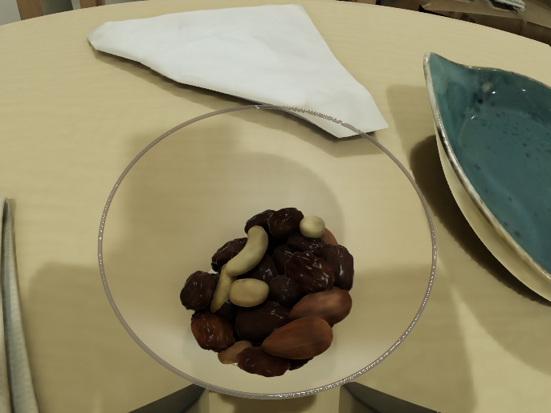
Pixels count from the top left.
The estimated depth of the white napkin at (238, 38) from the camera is 25.8 cm.
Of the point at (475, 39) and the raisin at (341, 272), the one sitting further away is the point at (475, 39).
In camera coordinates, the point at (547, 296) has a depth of 12.7 cm.
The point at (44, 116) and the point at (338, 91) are 20.3 cm apart.
